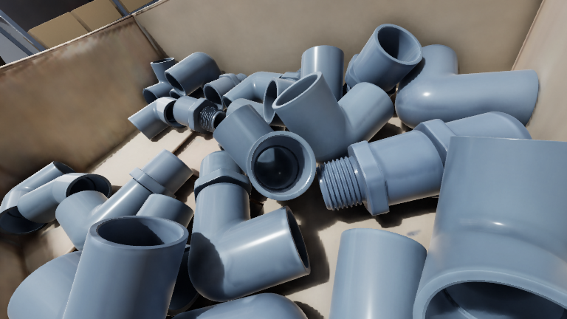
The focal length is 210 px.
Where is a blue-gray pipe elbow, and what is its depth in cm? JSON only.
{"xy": [281, 151], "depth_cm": 11.3}
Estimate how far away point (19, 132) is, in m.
0.170
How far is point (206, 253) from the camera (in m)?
0.074
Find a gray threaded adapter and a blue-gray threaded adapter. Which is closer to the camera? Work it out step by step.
Gray threaded adapter: pixel (196, 111), depth ≈ 16.5 cm
Blue-gray threaded adapter: pixel (378, 162), depth ≈ 7.3 cm
Compare the depths: 7.3 < 16.5
Closer to the camera: blue-gray threaded adapter
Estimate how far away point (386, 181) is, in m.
0.071
